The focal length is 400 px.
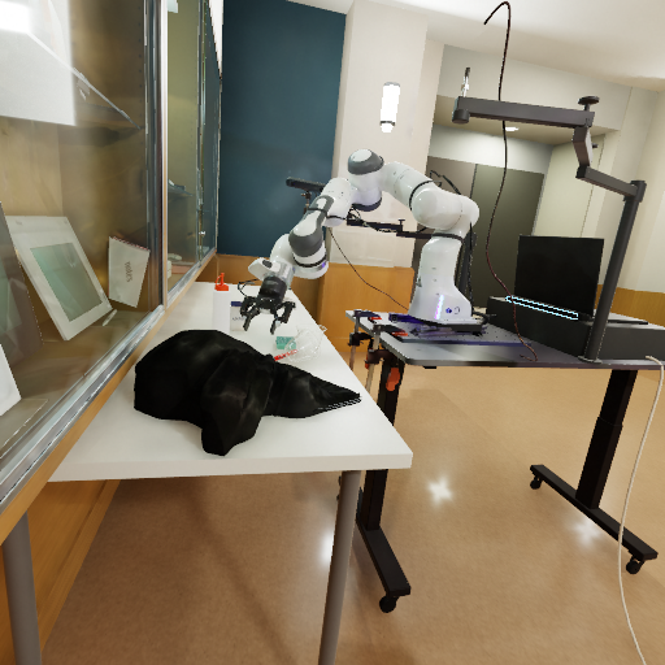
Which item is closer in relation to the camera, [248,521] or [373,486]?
[373,486]

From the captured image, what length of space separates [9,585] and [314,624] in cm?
84.4

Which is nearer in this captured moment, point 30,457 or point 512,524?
point 30,457

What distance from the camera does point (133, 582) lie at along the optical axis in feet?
4.22

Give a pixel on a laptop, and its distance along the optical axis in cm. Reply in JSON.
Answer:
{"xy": [561, 261], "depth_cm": 129.8}

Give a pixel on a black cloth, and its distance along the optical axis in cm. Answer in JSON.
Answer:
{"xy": [166, 381], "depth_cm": 71.9}

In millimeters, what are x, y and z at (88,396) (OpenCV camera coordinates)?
(-341, 90, 563)

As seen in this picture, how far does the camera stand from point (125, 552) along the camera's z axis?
139.3 centimetres

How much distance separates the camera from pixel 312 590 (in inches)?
52.10

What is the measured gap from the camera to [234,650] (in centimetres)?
111.6

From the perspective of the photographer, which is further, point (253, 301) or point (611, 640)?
point (611, 640)

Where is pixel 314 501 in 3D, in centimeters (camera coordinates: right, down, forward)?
(-7.6, 73.7, 174.7)

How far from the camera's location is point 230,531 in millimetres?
1533

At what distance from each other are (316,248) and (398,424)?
66.64 inches

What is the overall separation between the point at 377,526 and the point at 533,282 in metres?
1.04

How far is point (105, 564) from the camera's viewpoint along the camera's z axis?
1340 millimetres

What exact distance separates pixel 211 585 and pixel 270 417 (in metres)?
0.87

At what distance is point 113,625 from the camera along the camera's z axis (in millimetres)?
1148

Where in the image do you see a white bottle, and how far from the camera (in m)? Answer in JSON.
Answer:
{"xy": [224, 324], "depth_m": 1.245}

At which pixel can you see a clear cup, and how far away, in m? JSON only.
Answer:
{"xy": [307, 339], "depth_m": 1.115}

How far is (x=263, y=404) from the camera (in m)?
0.74
